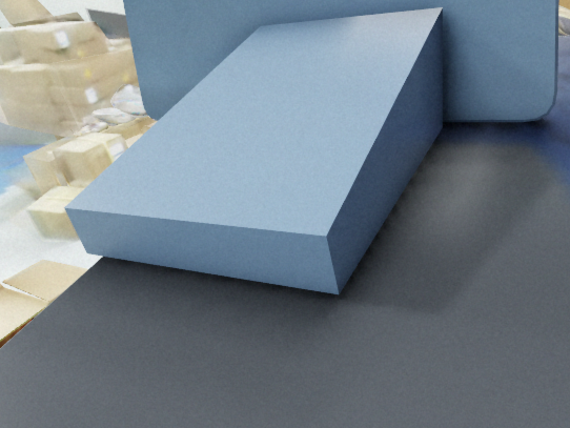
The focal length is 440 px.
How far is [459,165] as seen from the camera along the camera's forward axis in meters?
0.131

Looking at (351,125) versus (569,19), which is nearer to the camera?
(351,125)

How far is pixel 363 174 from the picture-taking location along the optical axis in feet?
0.327

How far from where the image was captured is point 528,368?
0.234 feet

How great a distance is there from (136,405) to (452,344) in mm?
57

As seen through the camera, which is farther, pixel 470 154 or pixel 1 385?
pixel 470 154

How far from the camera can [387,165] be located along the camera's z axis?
4.40 inches

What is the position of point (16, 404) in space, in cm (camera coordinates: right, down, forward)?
(-4.8, 3.4, 9.7)

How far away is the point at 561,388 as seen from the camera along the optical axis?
6.7 cm

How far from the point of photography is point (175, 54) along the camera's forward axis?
0.212 m

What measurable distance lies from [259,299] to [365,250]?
0.026m

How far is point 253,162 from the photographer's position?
0.114 m

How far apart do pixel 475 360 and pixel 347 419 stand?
0.023m

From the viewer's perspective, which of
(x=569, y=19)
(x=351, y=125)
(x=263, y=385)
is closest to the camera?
(x=263, y=385)

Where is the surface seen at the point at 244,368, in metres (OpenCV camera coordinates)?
(-0.006, 0.027, 0.088)

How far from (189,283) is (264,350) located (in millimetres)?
32

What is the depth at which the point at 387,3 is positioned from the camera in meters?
0.151

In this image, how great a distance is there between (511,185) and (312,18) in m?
0.103

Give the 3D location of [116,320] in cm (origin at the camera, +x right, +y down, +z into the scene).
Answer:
(-3.6, 2.2, 11.0)

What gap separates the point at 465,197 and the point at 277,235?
56 mm

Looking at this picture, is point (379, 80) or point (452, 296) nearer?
point (452, 296)

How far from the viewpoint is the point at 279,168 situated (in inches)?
4.27

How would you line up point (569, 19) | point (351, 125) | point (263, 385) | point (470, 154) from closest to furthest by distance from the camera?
point (263, 385) < point (351, 125) < point (470, 154) < point (569, 19)
